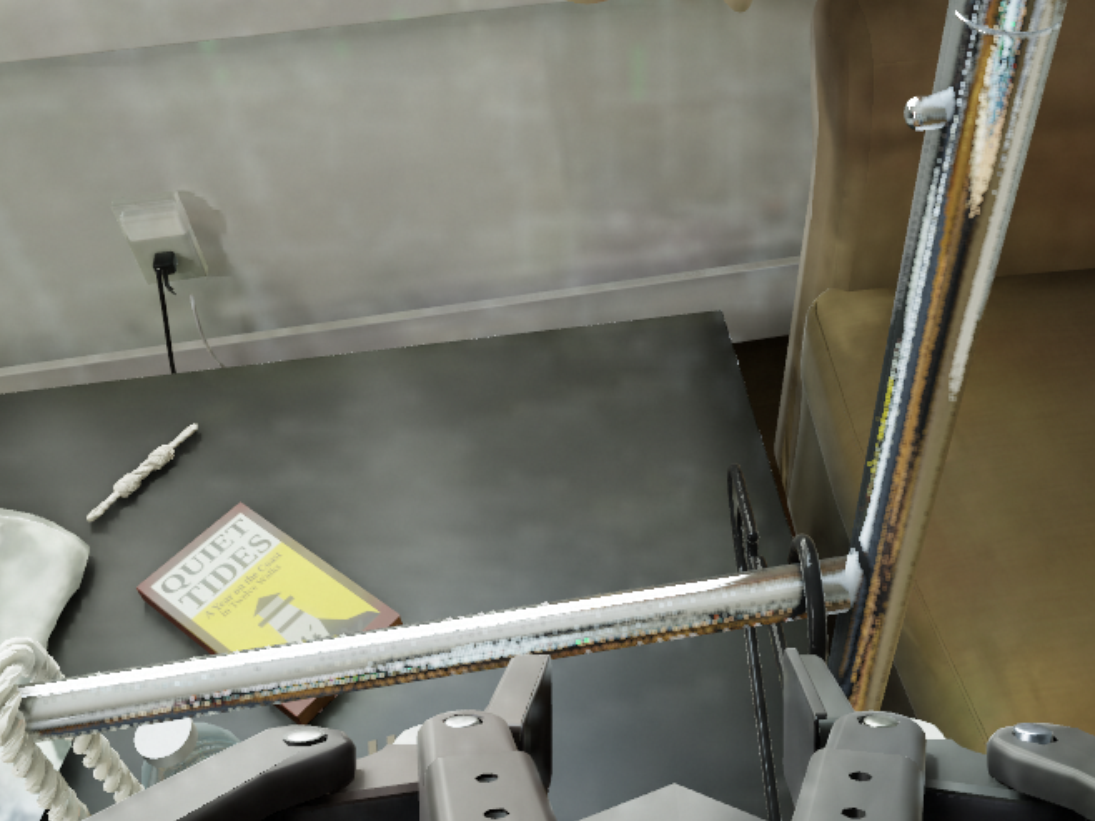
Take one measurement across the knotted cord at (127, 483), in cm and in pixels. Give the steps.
Actual span ~ 12.1 cm
Opposite edges: (87, 519), (197, 424)
Apparent span = sqrt((197 - 87)**2 + (519 - 424)**2) = 145 px
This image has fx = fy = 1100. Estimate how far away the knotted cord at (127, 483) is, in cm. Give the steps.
Distance = focal length * actual span / apparent span = 1100 * 12.1 / 145 = 91.8 cm
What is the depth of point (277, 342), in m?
1.540
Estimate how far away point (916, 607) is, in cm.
90.3
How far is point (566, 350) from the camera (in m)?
1.079
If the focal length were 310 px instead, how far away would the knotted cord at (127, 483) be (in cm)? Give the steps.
Distance = focal length * actual span / apparent span = 310 * 12.1 / 145 = 25.9 cm
